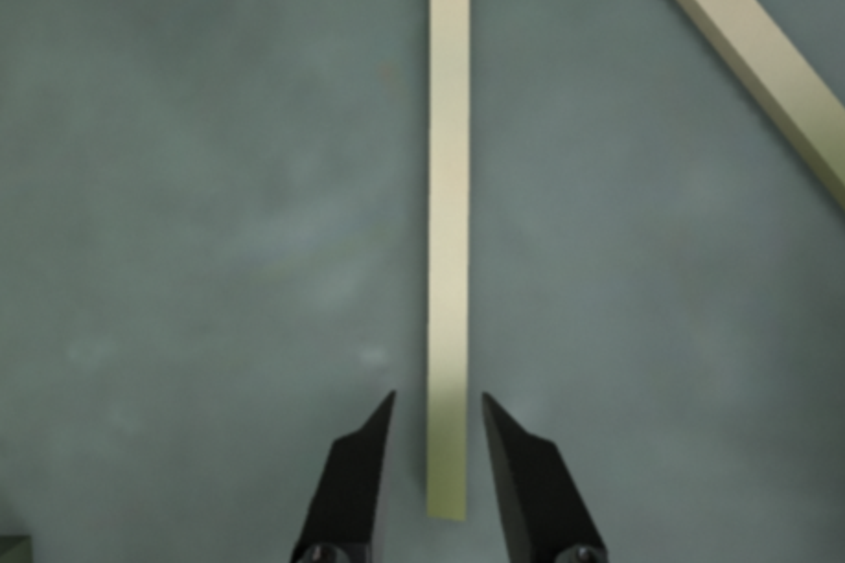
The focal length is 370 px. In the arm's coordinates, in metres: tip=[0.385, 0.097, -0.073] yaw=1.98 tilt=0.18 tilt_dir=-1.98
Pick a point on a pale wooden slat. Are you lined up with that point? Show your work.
Pale wooden slat: at (448, 479)
Where the gripper would land: (443, 377)
Error right in the image ≈ 0.002 m
Error up in the image ≈ -0.038 m
Image right, in the arm's axes = (cos(yaw), sin(yaw)) = (cos(1.98), sin(1.98)) = (-0.398, 0.917)
Image up, in the arm's axes = (-sin(yaw), cos(yaw)) = (-0.917, -0.398)
Move = error right × image right + error up × image up = 0.002 × (-0.398, 0.917) + (-0.038) × (-0.917, -0.398) = (0.034, 0.017) m
New position = tip + move = (0.385, 0.097) + (0.034, 0.017) = (0.419, 0.114) m
Length of the move = √(0.034² + 0.017²) = 0.038 m
Lined up (within 0.02 m)? 0.038 ≥ 0.02, so no
